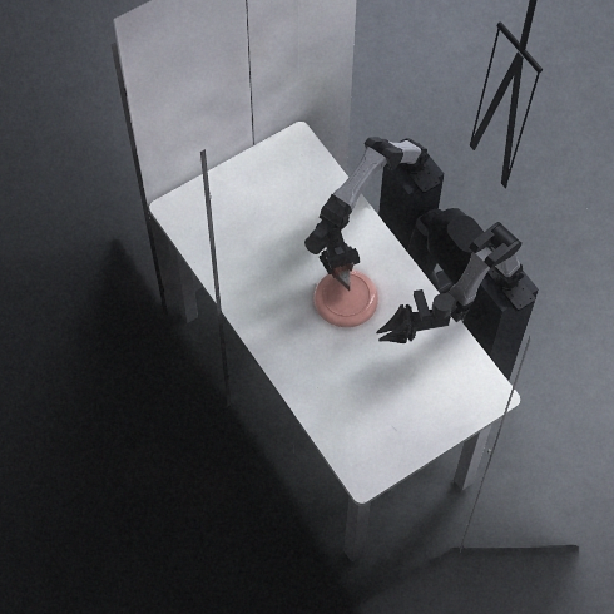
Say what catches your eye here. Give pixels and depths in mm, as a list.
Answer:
- pink plate (342, 303): 4493 mm

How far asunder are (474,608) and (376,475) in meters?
0.853

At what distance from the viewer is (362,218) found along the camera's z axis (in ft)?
15.280

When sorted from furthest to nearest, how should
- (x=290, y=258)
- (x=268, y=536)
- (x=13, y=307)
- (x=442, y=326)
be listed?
1. (x=13, y=307)
2. (x=268, y=536)
3. (x=290, y=258)
4. (x=442, y=326)

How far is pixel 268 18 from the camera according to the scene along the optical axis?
4247 millimetres

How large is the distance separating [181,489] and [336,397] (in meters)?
0.910

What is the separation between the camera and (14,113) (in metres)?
5.717

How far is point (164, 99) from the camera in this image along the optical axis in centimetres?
426.1

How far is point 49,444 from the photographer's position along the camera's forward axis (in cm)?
511.2

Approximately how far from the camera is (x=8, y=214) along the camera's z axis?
551.6 centimetres

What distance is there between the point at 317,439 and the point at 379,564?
79.6cm

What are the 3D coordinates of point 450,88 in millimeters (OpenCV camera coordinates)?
(565, -860, 5784)

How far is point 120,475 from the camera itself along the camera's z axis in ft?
16.611

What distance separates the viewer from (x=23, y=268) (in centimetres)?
541.6

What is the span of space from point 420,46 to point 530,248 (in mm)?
991

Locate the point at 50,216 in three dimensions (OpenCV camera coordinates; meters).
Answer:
(-0.961, -0.341, 5.515)

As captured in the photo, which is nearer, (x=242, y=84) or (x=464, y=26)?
(x=242, y=84)

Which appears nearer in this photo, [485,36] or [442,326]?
[442,326]
